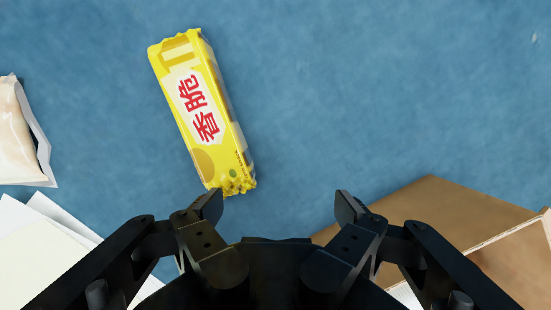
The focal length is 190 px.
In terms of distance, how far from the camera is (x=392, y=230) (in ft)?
0.314

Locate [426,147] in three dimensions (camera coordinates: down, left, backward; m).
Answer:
(-0.010, -0.206, -0.258)

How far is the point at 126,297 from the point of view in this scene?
0.076 m

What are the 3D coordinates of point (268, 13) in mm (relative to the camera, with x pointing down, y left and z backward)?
(-166, 8, -222)

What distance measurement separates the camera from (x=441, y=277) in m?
0.067

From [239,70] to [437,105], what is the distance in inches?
10.17

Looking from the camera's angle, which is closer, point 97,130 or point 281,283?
point 281,283

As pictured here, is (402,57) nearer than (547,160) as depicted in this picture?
Yes

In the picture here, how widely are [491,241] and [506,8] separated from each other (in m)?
0.273

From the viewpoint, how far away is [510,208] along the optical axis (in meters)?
0.171

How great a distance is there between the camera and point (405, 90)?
24.3cm

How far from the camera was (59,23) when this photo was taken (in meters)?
0.220

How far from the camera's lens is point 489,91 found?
245 millimetres

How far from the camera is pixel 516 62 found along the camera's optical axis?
0.783 ft

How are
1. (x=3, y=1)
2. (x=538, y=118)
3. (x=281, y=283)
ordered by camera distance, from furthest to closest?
(x=538, y=118) > (x=3, y=1) > (x=281, y=283)

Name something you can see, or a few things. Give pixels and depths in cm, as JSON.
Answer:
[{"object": "yellow snack packet", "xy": [226, 168], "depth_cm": 21.5}, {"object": "white paper sheets", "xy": [13, 221], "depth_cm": 25.9}]

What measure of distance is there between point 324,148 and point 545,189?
33.0cm

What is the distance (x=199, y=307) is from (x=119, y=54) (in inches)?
11.47
